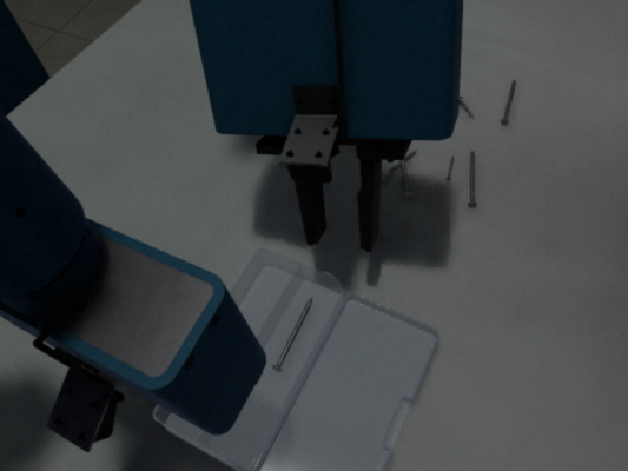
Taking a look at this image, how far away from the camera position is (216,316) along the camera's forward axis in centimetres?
19.7

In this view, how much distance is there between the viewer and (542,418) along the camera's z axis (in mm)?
340

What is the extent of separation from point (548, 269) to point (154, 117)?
1.192ft

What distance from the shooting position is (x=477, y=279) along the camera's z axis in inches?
15.54

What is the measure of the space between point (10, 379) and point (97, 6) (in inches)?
73.38

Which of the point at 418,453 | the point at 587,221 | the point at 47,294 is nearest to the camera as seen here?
the point at 47,294

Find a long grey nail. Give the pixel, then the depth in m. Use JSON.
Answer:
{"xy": [291, 338], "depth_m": 0.372}

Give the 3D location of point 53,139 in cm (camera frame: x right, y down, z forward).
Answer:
(-24.3, -9.0, 50.5)

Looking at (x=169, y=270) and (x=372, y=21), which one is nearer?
(x=169, y=270)

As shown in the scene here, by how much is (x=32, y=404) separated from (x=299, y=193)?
9.07 inches

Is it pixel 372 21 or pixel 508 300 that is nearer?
pixel 372 21

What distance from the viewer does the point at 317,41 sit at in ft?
0.928

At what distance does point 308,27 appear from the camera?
0.920 ft

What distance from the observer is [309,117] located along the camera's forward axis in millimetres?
304

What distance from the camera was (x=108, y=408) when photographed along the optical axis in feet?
0.882

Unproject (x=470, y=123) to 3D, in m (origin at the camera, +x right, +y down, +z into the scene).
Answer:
(0.135, -0.097, 0.478)

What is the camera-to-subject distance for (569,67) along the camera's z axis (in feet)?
1.661

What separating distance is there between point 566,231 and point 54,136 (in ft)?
1.475
